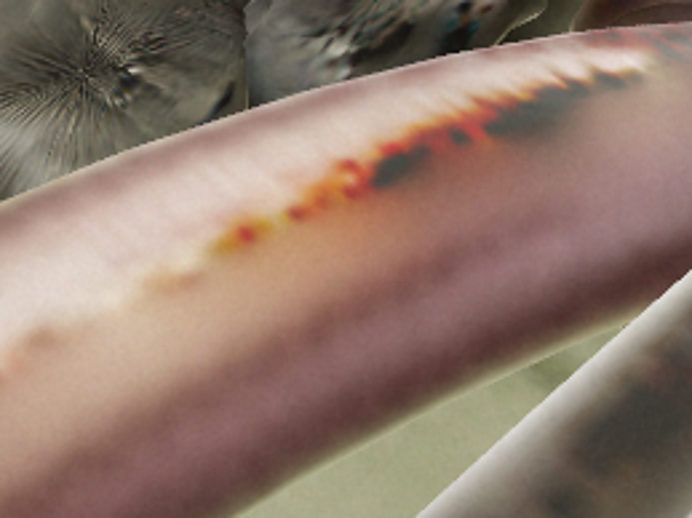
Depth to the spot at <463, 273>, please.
~12.9 cm
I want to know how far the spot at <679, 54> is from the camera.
~16.0 cm
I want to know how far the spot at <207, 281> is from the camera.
~11.4 cm
